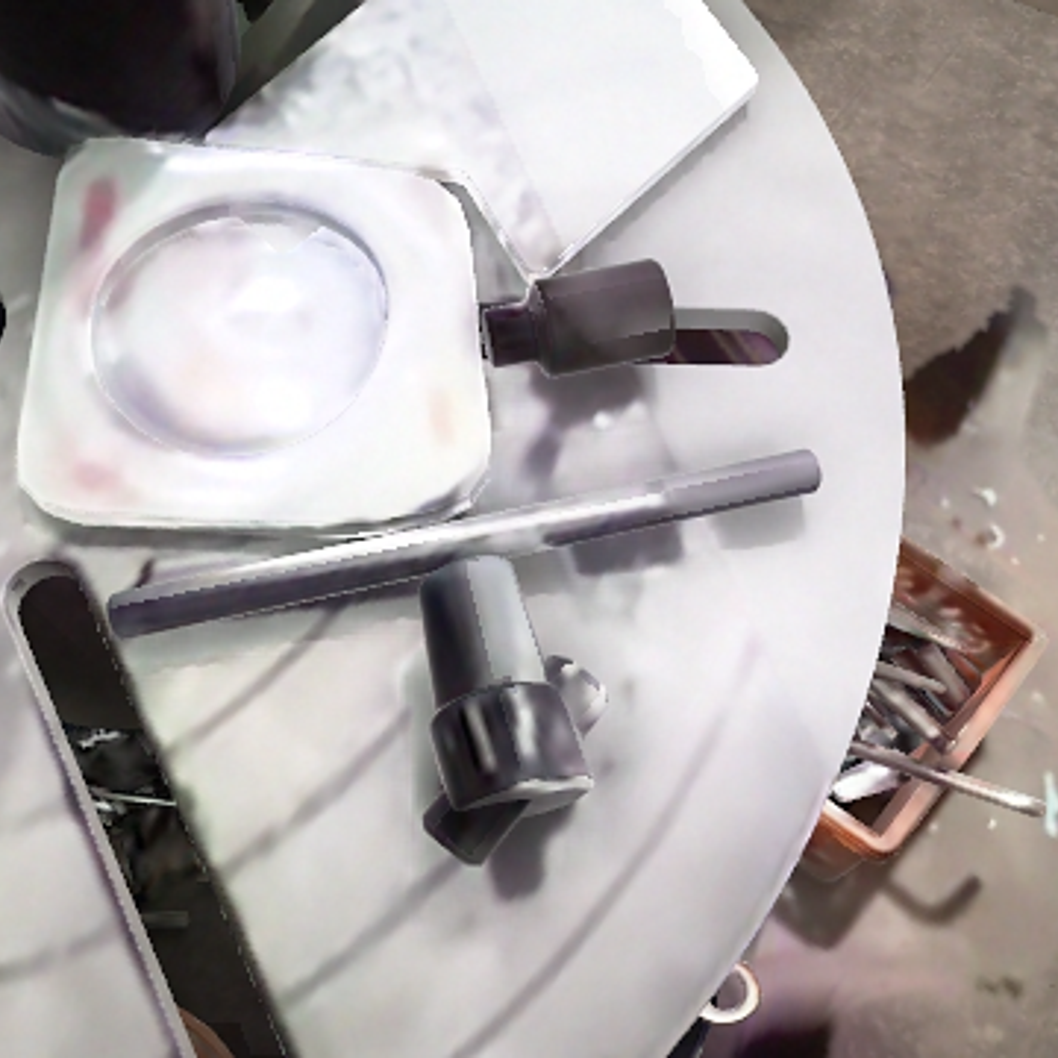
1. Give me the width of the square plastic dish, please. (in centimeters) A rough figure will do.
about 7 cm
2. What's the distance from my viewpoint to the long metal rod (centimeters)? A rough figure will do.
about 17 cm
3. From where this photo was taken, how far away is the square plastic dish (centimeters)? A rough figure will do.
about 20 cm
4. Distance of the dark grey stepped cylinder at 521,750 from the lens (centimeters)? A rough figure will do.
about 15 cm
